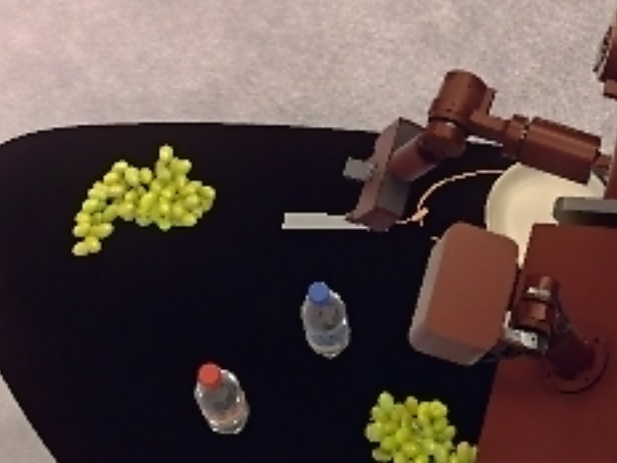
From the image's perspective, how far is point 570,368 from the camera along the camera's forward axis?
1646 mm

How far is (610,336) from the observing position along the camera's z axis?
167.1 centimetres

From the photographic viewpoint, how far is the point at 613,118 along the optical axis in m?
3.163

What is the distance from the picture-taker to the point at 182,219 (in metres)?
2.699

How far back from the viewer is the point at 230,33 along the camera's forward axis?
10.784ft

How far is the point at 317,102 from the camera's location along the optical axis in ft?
10.570

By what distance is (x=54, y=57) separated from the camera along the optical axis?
3.297 meters

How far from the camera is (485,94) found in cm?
225.8

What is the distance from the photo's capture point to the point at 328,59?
325.1cm
